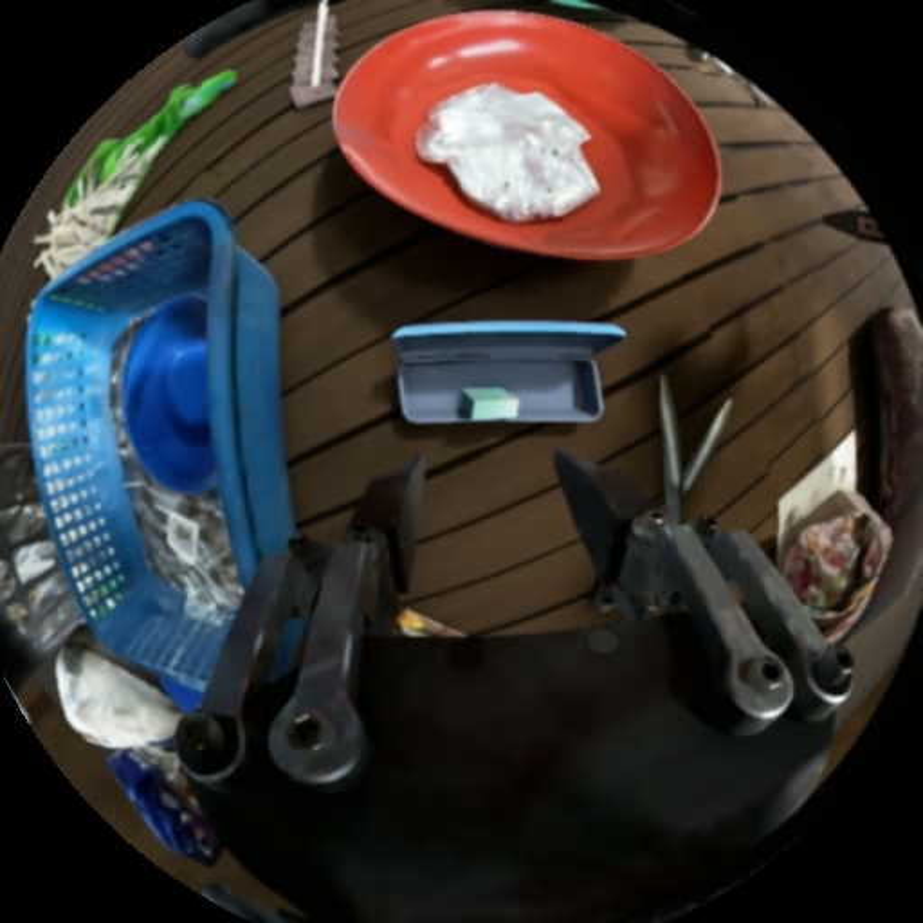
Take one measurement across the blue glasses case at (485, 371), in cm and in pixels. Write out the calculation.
True size ≈ 15.8 cm
Opposite edges: (396, 372), (596, 370)
Apparent size = sqrt((596 - 396)^2 + (372 - 370)^2) = 200 px
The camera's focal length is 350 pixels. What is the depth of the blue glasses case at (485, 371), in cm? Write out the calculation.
Depth = focal length * true size / apparent size = 350 * 15.8 / 200 = 27.6 cm
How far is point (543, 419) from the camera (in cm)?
25.7
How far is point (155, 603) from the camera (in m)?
0.296
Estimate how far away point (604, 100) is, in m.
0.183
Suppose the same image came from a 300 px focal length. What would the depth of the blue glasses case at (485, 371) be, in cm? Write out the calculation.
Depth = focal length * true size / apparent size = 300 * 15.8 / 200 = 23.7 cm
